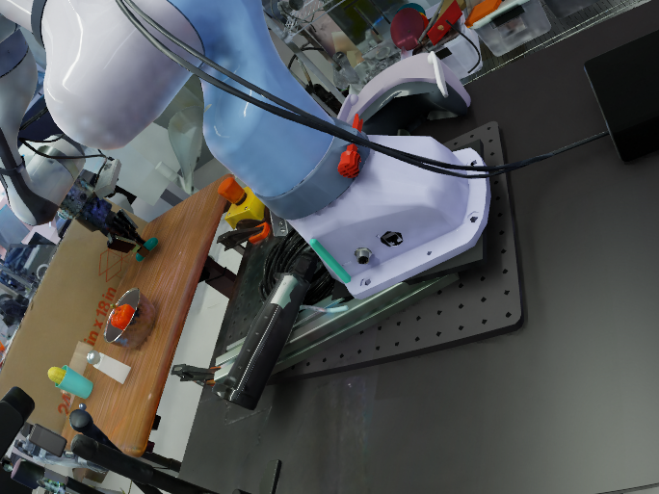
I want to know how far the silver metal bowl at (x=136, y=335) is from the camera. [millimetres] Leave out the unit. 838
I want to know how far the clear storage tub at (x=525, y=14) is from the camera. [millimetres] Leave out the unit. 1535
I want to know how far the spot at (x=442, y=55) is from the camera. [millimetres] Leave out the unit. 1698
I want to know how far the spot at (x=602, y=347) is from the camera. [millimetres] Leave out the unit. 386
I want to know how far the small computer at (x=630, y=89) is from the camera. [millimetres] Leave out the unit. 445
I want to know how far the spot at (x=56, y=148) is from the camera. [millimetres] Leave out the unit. 817
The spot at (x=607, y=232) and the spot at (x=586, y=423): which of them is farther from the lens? spot at (x=607, y=232)
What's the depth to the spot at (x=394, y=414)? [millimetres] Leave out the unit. 494
